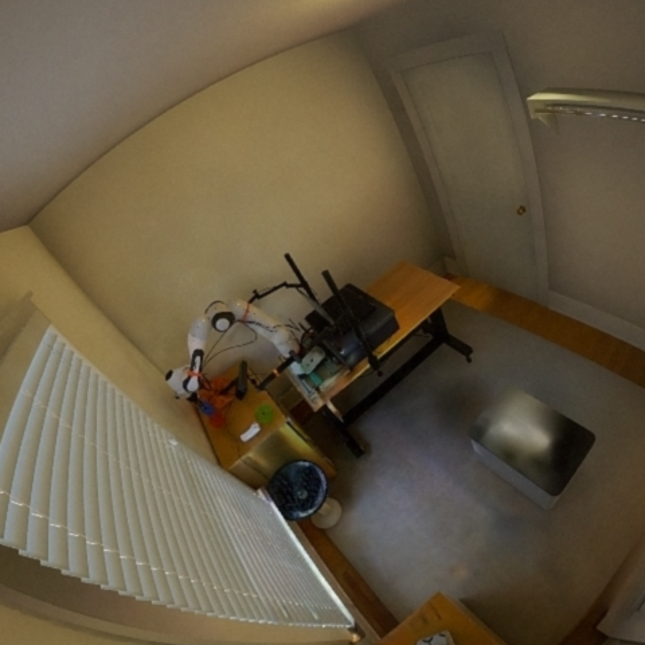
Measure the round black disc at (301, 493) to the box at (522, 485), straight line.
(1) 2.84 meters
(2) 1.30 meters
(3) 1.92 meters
(2) 1.30 meters
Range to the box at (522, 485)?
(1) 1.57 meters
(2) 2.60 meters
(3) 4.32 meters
(1) 1.57 meters
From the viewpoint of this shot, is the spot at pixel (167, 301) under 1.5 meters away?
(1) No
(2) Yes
(1) No
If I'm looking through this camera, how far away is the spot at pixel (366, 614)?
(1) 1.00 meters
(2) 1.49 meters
(2) 1.49 meters
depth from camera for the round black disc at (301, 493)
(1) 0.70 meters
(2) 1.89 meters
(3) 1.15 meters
(2) 1.89 meters
